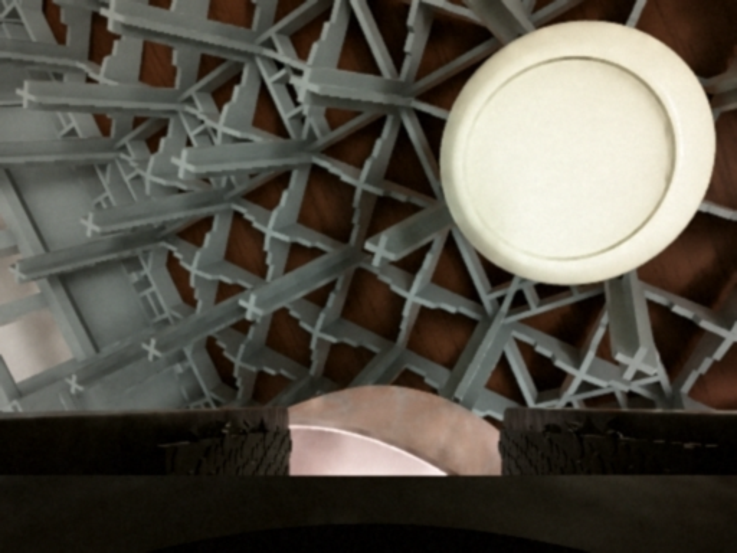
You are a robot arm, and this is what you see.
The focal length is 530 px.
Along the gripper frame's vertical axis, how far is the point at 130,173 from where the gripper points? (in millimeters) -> up: 59 millimeters
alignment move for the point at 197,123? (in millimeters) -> left: 94 millimeters, then up: 85 millimeters
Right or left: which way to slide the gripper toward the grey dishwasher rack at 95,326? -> left
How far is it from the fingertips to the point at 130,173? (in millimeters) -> about 261 millimeters
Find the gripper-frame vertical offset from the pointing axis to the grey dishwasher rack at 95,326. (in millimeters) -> down: 24 millimeters
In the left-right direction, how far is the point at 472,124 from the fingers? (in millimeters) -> right: 19 millimeters
